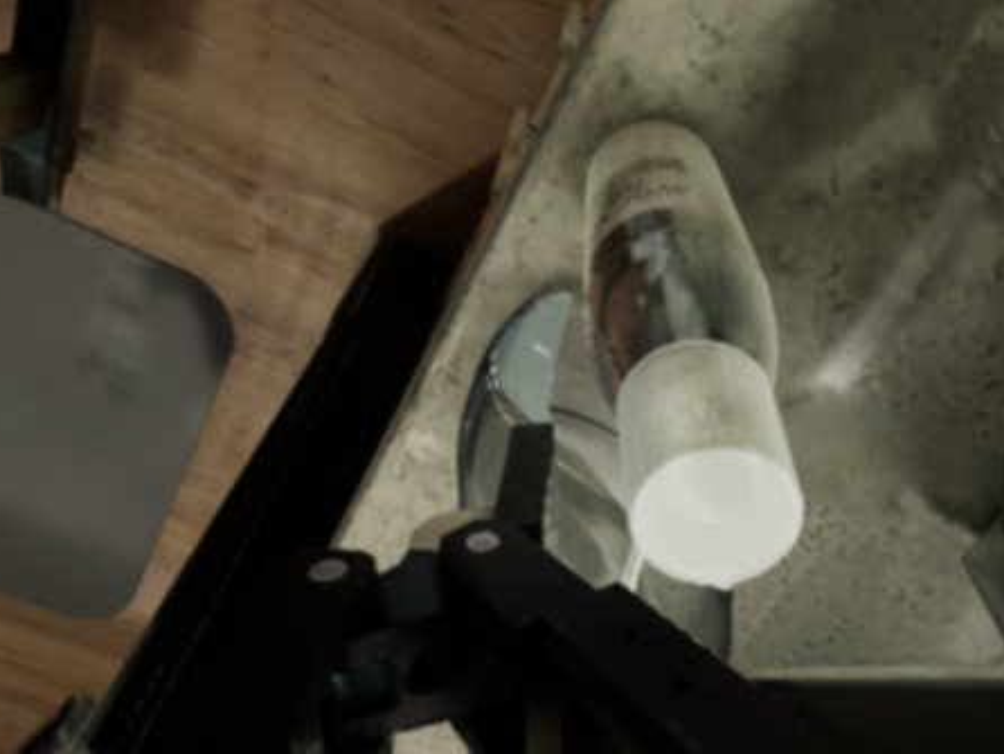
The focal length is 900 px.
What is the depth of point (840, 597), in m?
0.449
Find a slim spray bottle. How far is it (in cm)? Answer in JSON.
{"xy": [678, 284], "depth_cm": 21.5}
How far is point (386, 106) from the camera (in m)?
1.221
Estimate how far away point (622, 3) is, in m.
0.332
